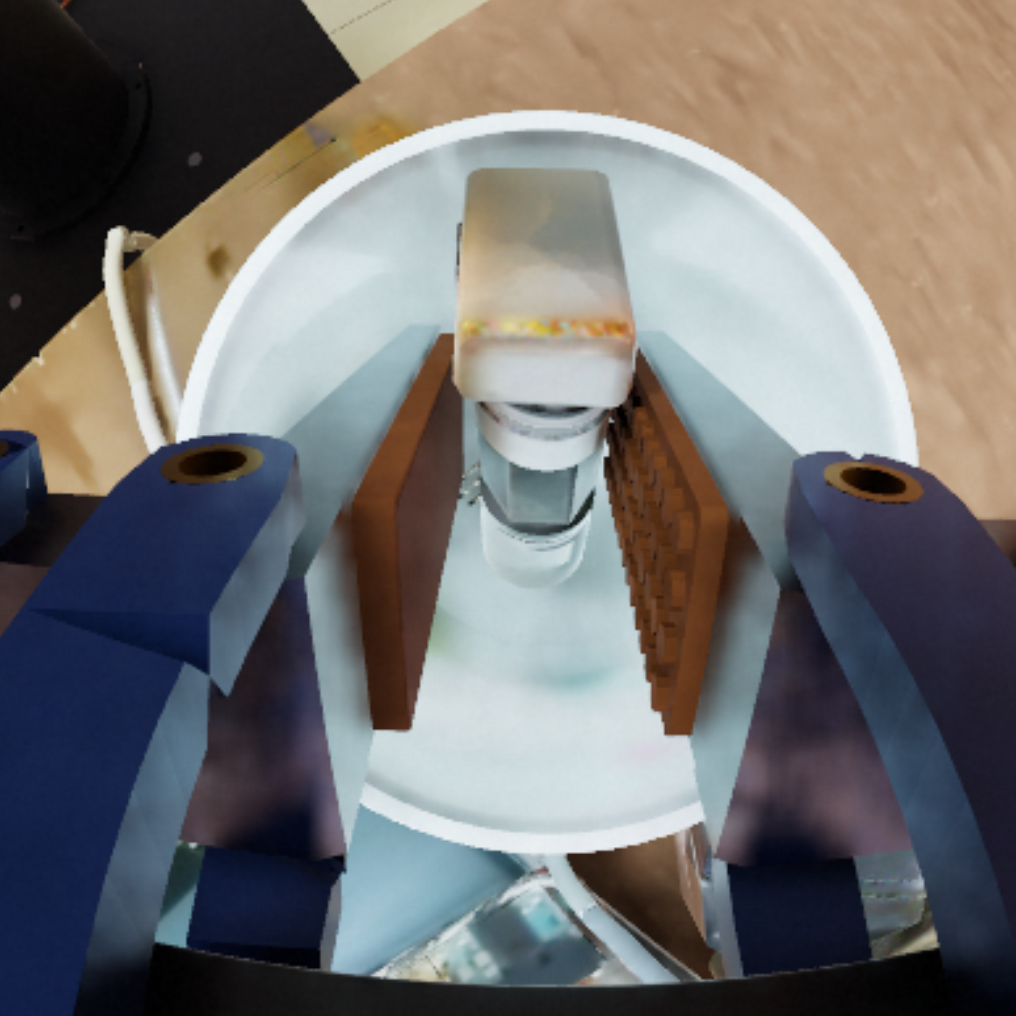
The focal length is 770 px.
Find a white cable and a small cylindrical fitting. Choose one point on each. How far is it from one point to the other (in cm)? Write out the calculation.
White cable: pixel (143, 405), depth ≈ 16.2 cm
Small cylindrical fitting: pixel (523, 324), depth ≈ 6.7 cm
Difference across the image ≈ 8.9 cm
Depth difference = 16.2 - 6.7 = 9.5 cm
Total distance = sqrt(difference across the image^2 + depth difference^2) = sqrt(8.9^2 + 9.5^2) = 13.0 cm
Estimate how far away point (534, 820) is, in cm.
8.2
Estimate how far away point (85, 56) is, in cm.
45.6
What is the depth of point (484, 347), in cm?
6.8
